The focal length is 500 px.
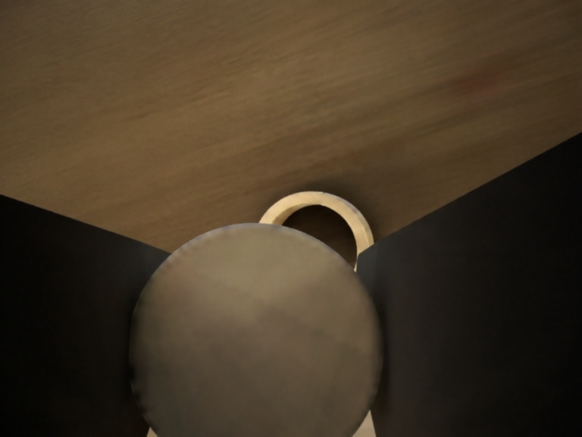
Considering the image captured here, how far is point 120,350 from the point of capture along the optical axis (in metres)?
0.06

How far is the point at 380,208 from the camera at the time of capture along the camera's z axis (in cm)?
17.7

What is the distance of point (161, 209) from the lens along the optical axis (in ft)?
0.66

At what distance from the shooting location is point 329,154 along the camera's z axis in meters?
0.18

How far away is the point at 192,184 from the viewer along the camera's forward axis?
197 mm

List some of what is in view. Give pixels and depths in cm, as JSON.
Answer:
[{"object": "wooden ring", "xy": [348, 210], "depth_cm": 16.5}, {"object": "wooden cylinder", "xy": [286, 300], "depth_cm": 5.7}]

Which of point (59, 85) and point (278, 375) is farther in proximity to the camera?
point (59, 85)

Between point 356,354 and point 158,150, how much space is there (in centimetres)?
16.2

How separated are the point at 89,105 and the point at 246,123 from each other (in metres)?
0.07

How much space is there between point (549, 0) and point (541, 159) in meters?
0.17

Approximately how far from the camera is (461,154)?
0.17 m

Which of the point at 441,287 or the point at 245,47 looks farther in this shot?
the point at 245,47

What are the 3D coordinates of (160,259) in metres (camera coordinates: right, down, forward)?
(-0.018, 0.006, 0.069)

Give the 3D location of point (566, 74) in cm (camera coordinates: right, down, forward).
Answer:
(8.8, -4.6, 16.1)

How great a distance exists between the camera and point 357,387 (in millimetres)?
57

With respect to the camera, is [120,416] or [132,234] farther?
[132,234]

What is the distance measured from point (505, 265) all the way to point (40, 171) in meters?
0.22

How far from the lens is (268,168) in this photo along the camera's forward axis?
0.19 meters
